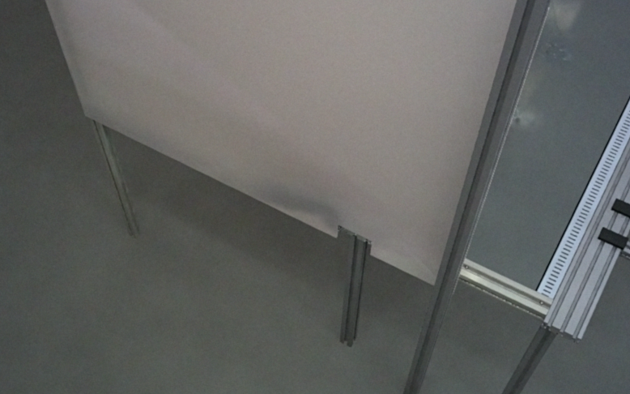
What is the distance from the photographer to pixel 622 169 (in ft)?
7.560

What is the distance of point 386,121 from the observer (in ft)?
5.826

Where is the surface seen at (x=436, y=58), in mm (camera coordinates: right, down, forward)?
(204, -233, 1558)

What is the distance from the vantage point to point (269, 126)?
2021 mm

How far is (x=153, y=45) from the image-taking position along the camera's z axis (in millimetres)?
2000

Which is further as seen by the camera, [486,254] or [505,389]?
[505,389]

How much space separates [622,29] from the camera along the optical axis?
2520mm

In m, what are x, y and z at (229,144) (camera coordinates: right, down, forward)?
(-0.203, -0.124, 2.182)

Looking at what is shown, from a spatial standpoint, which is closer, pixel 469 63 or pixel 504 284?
pixel 469 63

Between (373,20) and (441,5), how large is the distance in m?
0.150

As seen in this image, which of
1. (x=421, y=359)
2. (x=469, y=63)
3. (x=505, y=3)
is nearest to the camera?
(x=505, y=3)

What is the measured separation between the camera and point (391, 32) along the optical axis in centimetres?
156.1

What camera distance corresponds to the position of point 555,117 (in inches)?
93.56

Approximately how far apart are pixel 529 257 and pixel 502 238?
7.5cm

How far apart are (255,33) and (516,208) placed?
0.837 meters

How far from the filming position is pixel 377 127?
1.809 m

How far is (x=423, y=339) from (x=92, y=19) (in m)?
1.137

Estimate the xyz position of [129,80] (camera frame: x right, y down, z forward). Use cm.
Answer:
(-44.1, -27.7, 218.5)

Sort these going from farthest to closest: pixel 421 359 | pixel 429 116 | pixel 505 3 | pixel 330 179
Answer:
pixel 421 359 > pixel 330 179 > pixel 429 116 > pixel 505 3

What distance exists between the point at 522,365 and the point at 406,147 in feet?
2.744

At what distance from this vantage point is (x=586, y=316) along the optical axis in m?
2.099

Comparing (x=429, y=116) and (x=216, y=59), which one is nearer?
(x=429, y=116)

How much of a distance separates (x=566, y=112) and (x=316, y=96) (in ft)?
2.776
